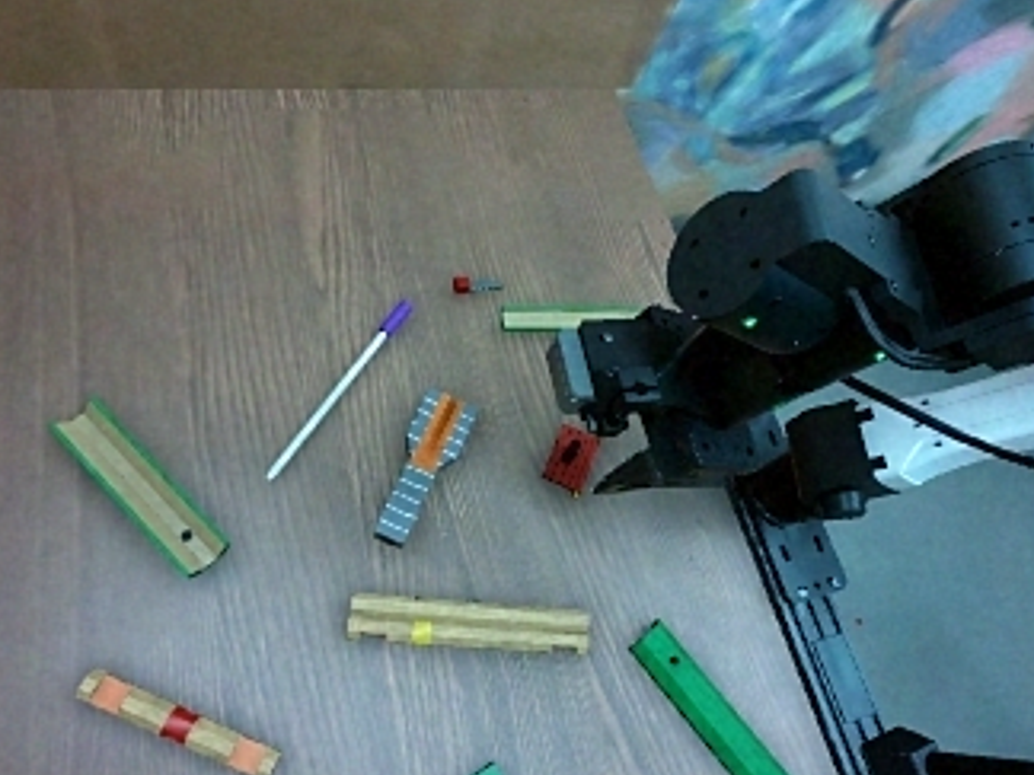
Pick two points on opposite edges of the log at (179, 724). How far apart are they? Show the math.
True size ≈ 14.4 cm
Opposite edges: (83, 681), (273, 767)
Apparent size = √((273 - 83)² + (767 - 681)²) = 209 px
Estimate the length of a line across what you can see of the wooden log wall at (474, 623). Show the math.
True size ≈ 19.5 cm
Opposite edges: (348, 616), (586, 631)
Apparent size = √((586 - 348)² + (631 - 616)²) = 238 px
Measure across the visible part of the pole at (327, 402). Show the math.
True size ≈ 20.9 cm
Opposite edges: (268, 477), (408, 303)
Apparent size = √((408 - 268)² + (477 - 303)²) = 223 px
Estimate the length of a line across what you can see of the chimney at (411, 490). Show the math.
True size ≈ 14.2 cm
Opposite edges: (388, 544), (451, 402)
Apparent size = √((451 - 388)² + (544 - 402)²) = 155 px
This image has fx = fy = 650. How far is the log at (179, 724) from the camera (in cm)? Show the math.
Distance from the camera = focal length · true size / apparent size = 650 · 14.4 / 209 = 44.8 cm
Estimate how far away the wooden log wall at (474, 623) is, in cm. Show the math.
Distance from the camera = focal length · true size / apparent size = 650 · 19.5 / 238 = 53.3 cm
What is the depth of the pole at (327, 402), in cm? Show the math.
Distance from the camera = focal length · true size / apparent size = 650 · 20.9 / 223 = 60.9 cm
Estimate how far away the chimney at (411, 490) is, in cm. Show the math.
Distance from the camera = focal length · true size / apparent size = 650 · 14.2 / 155 = 59.5 cm
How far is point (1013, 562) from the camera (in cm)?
164.3
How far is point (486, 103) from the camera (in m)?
0.79
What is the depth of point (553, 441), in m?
0.63
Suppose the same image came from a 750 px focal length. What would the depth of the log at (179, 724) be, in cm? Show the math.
Distance from the camera = focal length · true size / apparent size = 750 · 14.4 / 209 = 51.7 cm
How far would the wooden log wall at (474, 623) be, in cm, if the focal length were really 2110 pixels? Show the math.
Distance from the camera = focal length · true size / apparent size = 2110 · 19.5 / 238 = 172.9 cm
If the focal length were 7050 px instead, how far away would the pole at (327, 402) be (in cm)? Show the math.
Distance from the camera = focal length · true size / apparent size = 7050 · 20.9 / 223 = 660.7 cm
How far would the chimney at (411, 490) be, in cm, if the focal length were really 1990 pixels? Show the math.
Distance from the camera = focal length · true size / apparent size = 1990 · 14.2 / 155 = 182.3 cm
